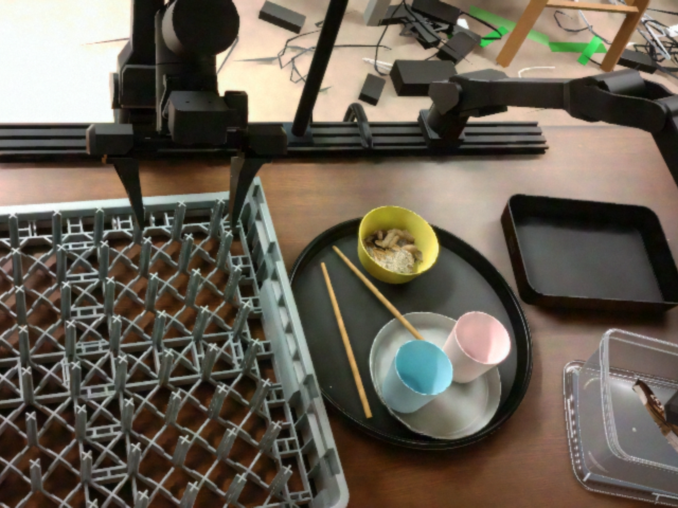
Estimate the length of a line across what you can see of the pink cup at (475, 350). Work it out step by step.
Physical size ≈ 7.3 cm
Edges: (456, 321), (488, 369)
Size in the image = √((488 - 456)² + (369 - 321)²) = 58 px
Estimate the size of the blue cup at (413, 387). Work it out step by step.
Physical size ≈ 10.0 cm
Edges: (401, 412), (435, 344)
Size in the image = √((435 - 401)² + (412 - 344)²) = 76 px
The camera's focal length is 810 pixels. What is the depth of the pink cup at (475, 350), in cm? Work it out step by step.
Depth = focal length × physical size / size in the image = 810 × 7.3 / 58 = 101.9 cm
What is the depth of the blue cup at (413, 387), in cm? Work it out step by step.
Depth = focal length × physical size / size in the image = 810 × 10.0 / 76 = 106.6 cm
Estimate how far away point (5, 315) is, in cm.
102.6
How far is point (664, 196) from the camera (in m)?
1.415
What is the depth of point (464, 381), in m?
1.098
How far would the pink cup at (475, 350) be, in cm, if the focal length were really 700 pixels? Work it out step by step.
Depth = focal length × physical size / size in the image = 700 × 7.3 / 58 = 88.1 cm
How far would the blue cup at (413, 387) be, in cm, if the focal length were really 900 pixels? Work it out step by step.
Depth = focal length × physical size / size in the image = 900 × 10.0 / 76 = 118.4 cm
